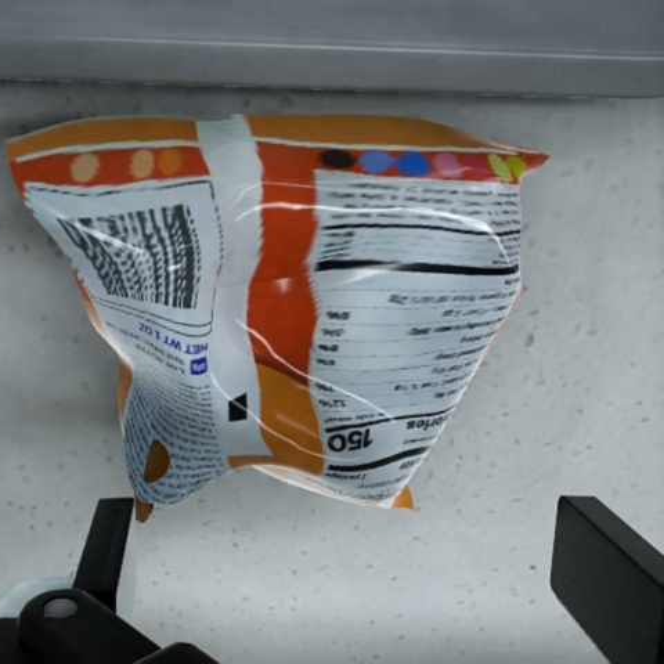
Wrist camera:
Lining my fingers up with the spot at 560,349 takes a sideways move of eight centimetres right.
From the end effector fingertips to the white orange snack bag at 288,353 it is four centimetres.
Moving straight along its axis, the tool tip reaches the level of the spot at 253,595 after twelve centimetres.
The approach depth from the fingertips to the spot at 560,349 is about eight centimetres.
In the camera picture, the jaws need to travel toward the spot at 560,349 by going up.
In image space, the end effector points at the spot at 253,595 after moving down.
